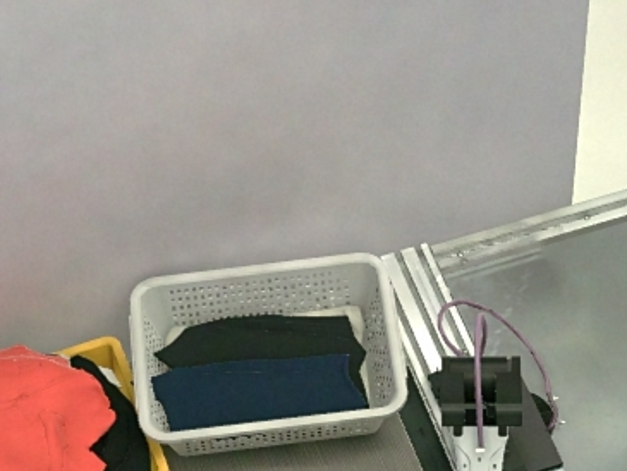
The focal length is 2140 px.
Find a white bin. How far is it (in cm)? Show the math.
Pixel: (145, 318)
Endpoints: (132, 371), (401, 338)
Apparent size = √((401 − 132)² + (371 − 338)²) = 271 px
Actual size ≈ 35.7 cm
Distance = focal length × actual size / apparent size = 2140 × 35.7 / 271 = 281.9 cm
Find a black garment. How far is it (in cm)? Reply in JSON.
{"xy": [273, 334], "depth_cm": 288.7}
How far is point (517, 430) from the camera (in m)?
2.828
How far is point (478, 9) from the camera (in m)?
2.672
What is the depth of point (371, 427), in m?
2.826
